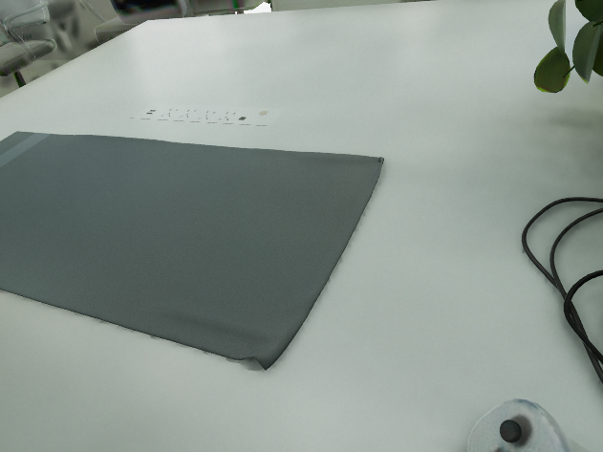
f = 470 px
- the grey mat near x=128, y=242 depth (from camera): 53.3 centimetres.
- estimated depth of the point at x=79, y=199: 63.0 centimetres.
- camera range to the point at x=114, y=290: 46.5 centimetres.
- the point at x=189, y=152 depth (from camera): 70.1 centimetres.
